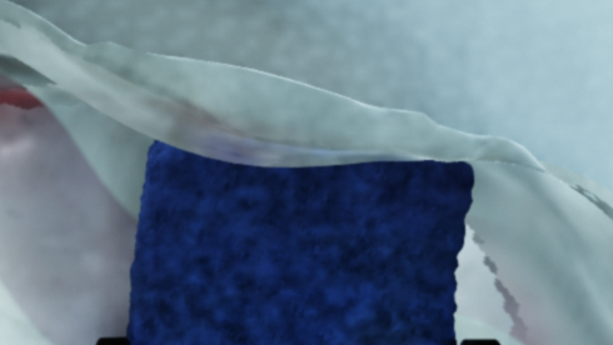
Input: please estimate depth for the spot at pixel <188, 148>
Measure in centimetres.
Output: ~9.6 centimetres
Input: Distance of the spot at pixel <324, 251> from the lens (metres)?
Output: ~0.148 metres
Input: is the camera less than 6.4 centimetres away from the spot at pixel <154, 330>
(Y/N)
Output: N
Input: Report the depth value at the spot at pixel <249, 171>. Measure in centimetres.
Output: ~14.2 centimetres
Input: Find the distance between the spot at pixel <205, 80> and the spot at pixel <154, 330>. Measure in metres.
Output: ~0.077 metres
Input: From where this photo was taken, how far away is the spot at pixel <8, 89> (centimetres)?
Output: ~14.5 centimetres
